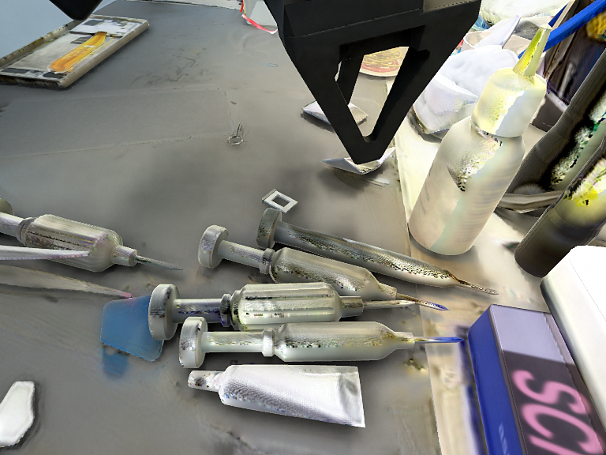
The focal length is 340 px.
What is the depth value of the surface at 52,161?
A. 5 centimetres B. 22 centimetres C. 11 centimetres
B.

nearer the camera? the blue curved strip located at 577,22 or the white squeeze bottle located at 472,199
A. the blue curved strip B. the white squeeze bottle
B.

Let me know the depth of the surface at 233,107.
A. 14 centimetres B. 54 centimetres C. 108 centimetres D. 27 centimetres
D.

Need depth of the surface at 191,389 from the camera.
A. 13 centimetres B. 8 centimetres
A.

